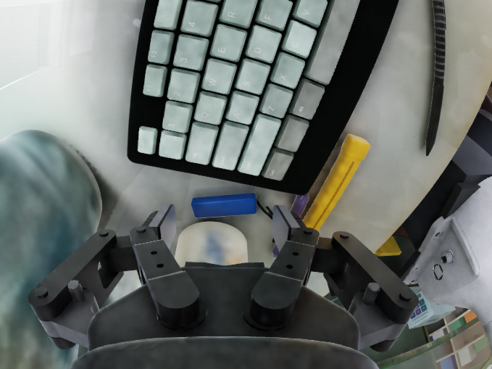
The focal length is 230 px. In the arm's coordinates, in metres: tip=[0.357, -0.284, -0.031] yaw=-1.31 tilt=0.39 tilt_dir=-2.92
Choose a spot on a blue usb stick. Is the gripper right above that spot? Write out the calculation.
Blue usb stick: at (237, 208)
Going straight down, the gripper lands at: (224, 192)
Offset right in the image ≈ 0.010 m
Offset up in the image ≈ -0.007 m
Image right, in the arm's axes = (cos(yaw), sin(yaw)) = (cos(-1.31), sin(-1.31)) = (0.258, -0.966)
Image up, in the arm's axes = (-sin(yaw), cos(yaw)) = (0.966, 0.258)
Move = offset right × image right + offset up × image up = 0.010 × (0.258, -0.966) + (-0.007) × (0.966, 0.258) = (-0.004, -0.011) m
New position = tip + move = (0.357, -0.284) + (-0.004, -0.011) = (0.353, -0.295) m
Distance to move = √((-0.004)² + (-0.011)²) = 0.012 m
Lined up (within 0.02 m)? 0.012 < 0.02, so yes
